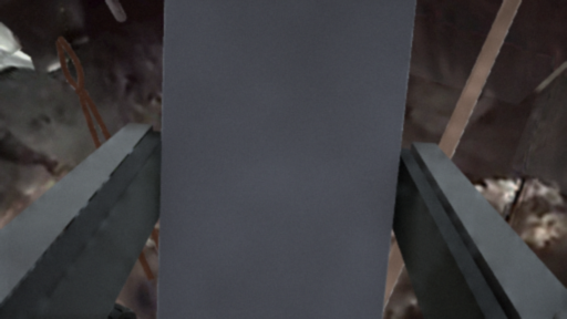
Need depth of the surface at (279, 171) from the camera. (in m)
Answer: 0.075 m
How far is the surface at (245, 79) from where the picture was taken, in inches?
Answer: 2.9 in
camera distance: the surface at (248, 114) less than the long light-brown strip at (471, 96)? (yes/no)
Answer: yes
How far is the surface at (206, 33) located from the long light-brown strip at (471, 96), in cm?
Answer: 22.0 cm
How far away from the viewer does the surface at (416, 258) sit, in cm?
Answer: 6.3 cm
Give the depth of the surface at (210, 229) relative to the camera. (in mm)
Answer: 77 mm
